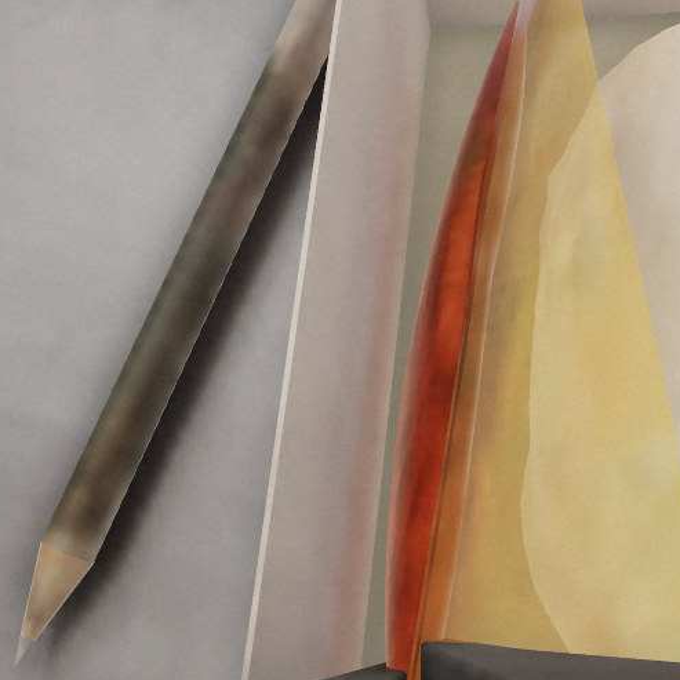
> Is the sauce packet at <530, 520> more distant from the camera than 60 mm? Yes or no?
Yes
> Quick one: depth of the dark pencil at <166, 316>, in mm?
About 150 mm
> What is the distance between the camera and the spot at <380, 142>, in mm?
About 124 mm
